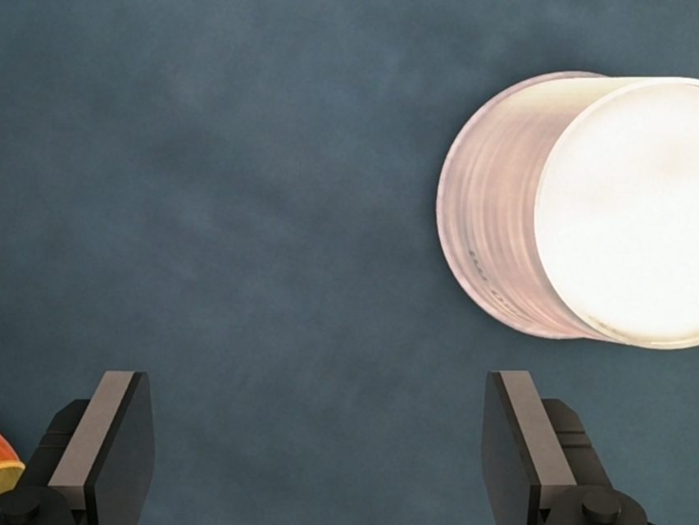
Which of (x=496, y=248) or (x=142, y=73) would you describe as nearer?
(x=496, y=248)

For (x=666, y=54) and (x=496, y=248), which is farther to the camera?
(x=666, y=54)

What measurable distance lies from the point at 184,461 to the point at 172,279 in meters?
0.05

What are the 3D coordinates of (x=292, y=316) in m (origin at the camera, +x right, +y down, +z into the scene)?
(-0.017, 0.015, 0.264)

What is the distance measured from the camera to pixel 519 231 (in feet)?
0.63

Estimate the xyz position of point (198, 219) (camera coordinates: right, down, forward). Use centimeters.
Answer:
(-4.3, -1.2, 26.1)

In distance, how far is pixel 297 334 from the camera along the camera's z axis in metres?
0.26

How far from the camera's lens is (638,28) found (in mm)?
258

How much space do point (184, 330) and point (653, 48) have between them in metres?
0.15

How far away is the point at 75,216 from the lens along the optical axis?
26.1cm

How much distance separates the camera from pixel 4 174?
259 mm

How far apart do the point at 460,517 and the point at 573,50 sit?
13.8 centimetres

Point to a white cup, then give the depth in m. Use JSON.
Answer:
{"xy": [664, 187], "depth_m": 0.185}

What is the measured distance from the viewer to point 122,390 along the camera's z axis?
0.15 m

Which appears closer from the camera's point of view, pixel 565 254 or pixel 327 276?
pixel 565 254

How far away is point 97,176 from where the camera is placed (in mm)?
260

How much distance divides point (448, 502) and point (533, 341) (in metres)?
0.05

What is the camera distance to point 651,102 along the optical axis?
7.24 inches
